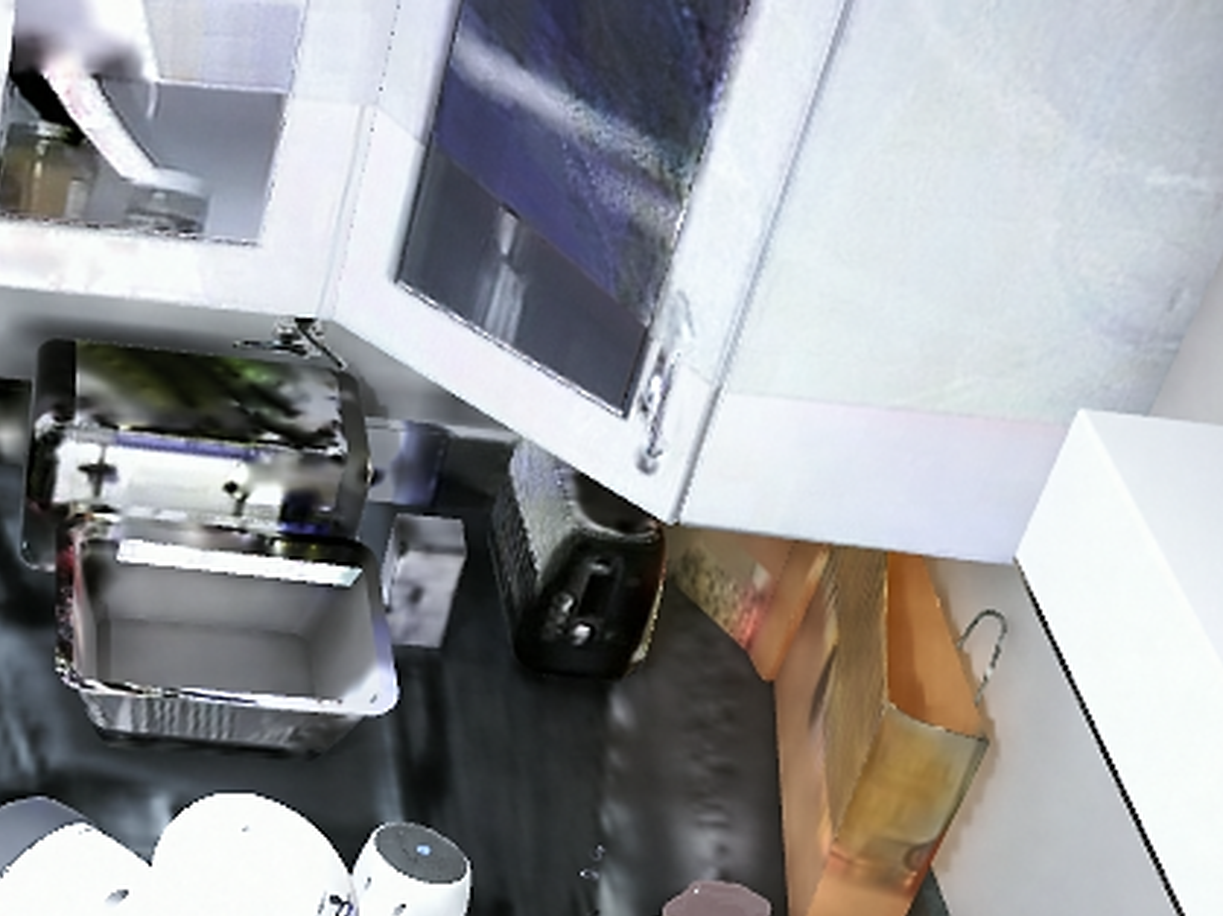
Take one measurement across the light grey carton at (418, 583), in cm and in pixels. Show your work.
Physical span ≈ 14.0 cm
Edges: (403, 644), (435, 516)
Span in pixels = sqrt((435 - 403)^2 + (644 - 516)^2) = 132 px
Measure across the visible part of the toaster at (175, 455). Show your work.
Physical span ≈ 35.0 cm
Edges: (23, 455), (370, 455)
Span in pixels = 370 - 23 = 347 px
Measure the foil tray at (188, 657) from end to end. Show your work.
Physical span ≈ 32.5 cm
Edges: (56, 626), (390, 652)
Span in pixels = sqrt((390 - 56)^2 + (652 - 626)^2) = 335 px
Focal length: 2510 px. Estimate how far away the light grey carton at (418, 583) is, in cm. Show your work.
Depth = focal length * physical span / span in pixels = 2510 * 14.0 / 132 = 266.2 cm
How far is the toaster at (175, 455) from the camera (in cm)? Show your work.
Depth = focal length * physical span / span in pixels = 2510 * 35.0 / 347 = 253.2 cm
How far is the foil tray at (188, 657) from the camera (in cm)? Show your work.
Depth = focal length * physical span / span in pixels = 2510 * 32.5 / 335 = 243.5 cm
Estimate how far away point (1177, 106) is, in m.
1.863
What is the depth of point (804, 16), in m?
1.812
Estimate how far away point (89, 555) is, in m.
2.532
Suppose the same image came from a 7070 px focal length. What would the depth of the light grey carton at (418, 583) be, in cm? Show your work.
Depth = focal length * physical span / span in pixels = 7070 * 14.0 / 132 = 749.8 cm
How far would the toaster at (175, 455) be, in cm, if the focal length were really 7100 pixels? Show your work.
Depth = focal length * physical span / span in pixels = 7100 * 35.0 / 347 = 716.1 cm
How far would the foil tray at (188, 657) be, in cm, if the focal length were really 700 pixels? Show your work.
Depth = focal length * physical span / span in pixels = 700 * 32.5 / 335 = 67.9 cm
